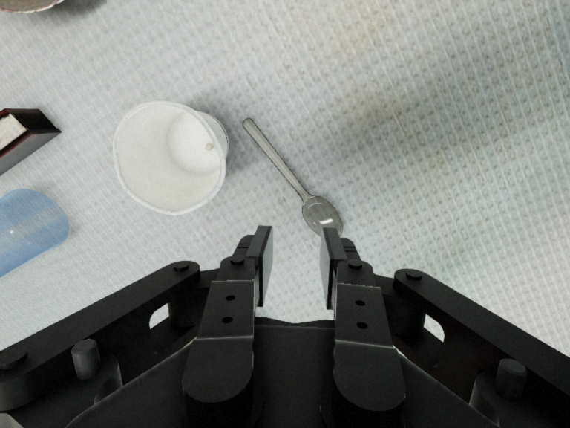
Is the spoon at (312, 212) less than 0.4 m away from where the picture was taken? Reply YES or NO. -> YES
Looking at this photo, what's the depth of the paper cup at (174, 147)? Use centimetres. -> 28.1 cm
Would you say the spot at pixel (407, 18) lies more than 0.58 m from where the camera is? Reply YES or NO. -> NO
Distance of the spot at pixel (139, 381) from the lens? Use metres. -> 0.064 m
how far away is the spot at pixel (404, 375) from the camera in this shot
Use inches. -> 2.6 in
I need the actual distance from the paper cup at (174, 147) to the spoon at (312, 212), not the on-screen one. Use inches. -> 5.4 in
